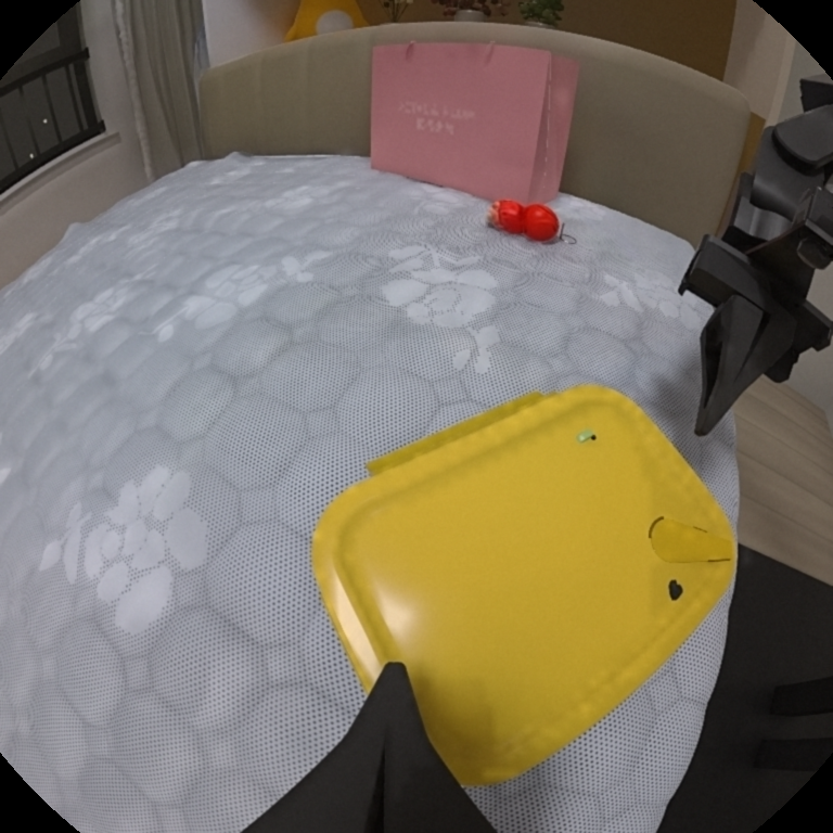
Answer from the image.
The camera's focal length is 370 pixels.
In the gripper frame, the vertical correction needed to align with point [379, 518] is 0.01 m up.
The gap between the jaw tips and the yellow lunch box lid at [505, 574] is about 0.07 m.
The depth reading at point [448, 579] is 0.14 m.
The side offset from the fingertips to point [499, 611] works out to 0.04 m to the right.
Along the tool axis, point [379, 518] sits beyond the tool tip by 0.07 m.
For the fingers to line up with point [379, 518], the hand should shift 0.01 m to the left.
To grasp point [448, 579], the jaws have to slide right.
